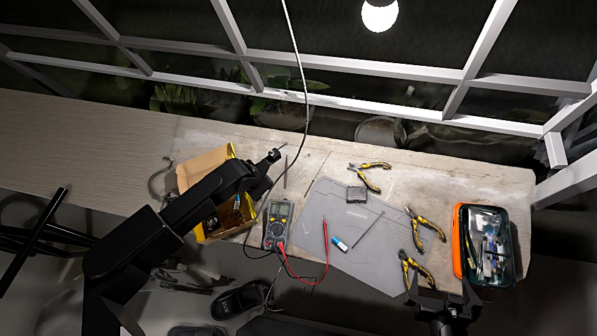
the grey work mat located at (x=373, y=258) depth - 0.903 metres
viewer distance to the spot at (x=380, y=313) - 1.346 metres
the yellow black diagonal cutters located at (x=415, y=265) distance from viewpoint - 0.862 metres
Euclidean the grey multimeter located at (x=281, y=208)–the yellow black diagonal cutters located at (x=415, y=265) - 0.393 metres
